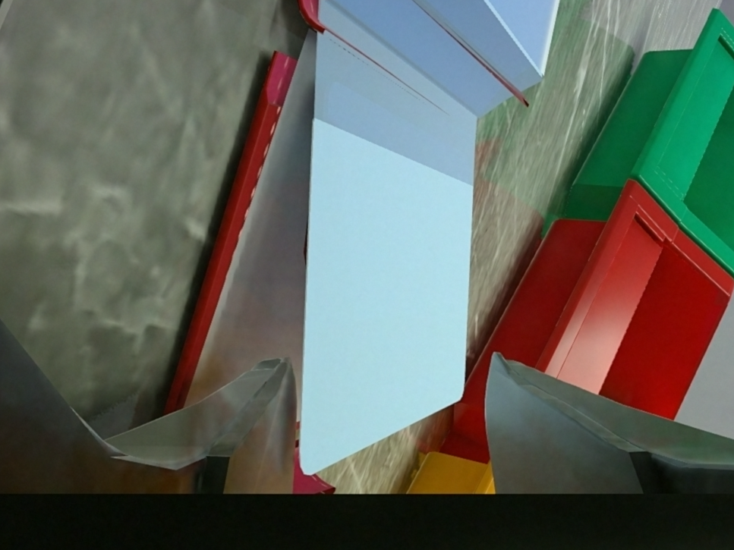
**What distance is the spot at (717,306) from the camera at?
A: 606 mm B: 367 mm**
B

**How much distance separates the camera from the spot at (203,212)?
A: 213 mm B: 124 mm**
B

**Tell me if the spot at (41,220) is nearer to the camera than 50 mm.
A: No B: Yes**
A

**I'd like to know the distance between the spot at (41,220) and the spot at (203,31).
A: 10 mm B: 18 mm C: 32 mm**
C

**For the spot at (718,193) and the spot at (663,440), which is farther from the camera?
A: the spot at (663,440) B: the spot at (718,193)**
B

**The spot at (203,31) nearer to the lens than the spot at (533,526)?
A: Yes B: No**
B

